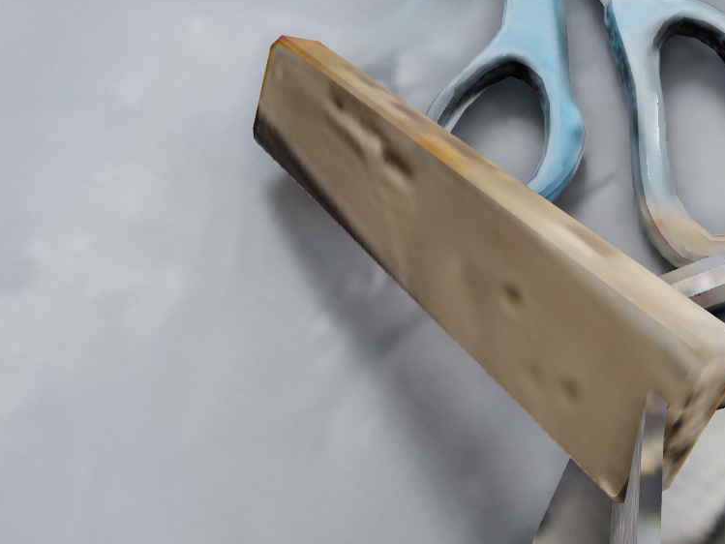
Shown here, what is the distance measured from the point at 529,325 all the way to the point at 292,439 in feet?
0.198

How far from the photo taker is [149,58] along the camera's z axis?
0.713ft

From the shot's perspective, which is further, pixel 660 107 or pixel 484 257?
pixel 660 107

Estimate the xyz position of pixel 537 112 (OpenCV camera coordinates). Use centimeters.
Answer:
(4.4, -4.0, 21.4)

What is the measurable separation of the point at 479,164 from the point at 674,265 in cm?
7.1

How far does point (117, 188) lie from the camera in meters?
0.197

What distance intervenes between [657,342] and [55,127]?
150 mm

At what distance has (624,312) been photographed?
0.112 meters

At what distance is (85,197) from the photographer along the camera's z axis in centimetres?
19.4

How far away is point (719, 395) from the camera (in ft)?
0.363

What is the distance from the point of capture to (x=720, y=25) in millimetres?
204

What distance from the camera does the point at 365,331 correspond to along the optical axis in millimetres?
182

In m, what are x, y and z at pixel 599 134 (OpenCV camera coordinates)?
(0.059, -0.034, 0.210)

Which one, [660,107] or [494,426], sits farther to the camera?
[660,107]

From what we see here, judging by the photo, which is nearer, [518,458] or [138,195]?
[518,458]

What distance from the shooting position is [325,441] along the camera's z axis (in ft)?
0.547

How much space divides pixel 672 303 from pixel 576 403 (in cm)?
2.0
